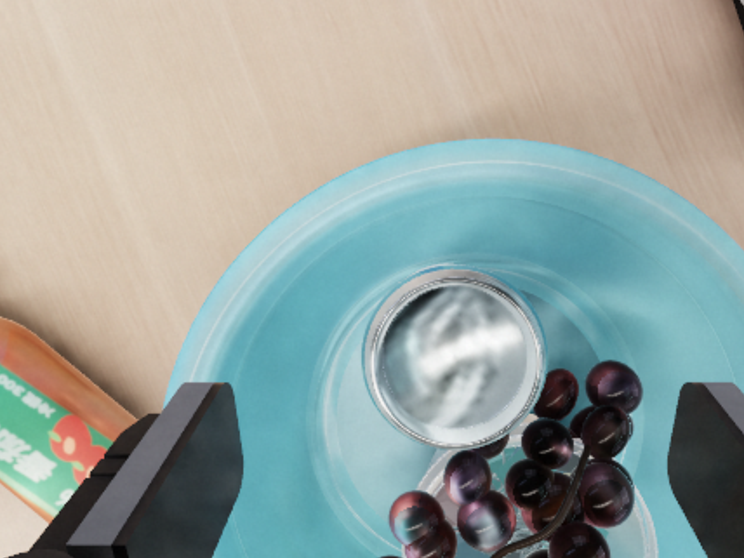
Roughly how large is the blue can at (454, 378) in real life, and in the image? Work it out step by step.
Real size ~ 5.0 cm
Edges: (454, 264), (454, 450)
Size in pixels = 450 - 264 = 186 px
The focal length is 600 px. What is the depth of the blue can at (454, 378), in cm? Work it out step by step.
Distance = focal length * real size / size in pixels = 600 * 5.0 / 186 = 16.1 cm
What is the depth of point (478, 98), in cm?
27.8
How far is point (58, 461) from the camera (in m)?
0.242
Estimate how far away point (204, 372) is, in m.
0.201
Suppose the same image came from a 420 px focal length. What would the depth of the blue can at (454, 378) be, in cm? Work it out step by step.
Distance = focal length * real size / size in pixels = 420 * 5.0 / 186 = 11.3 cm
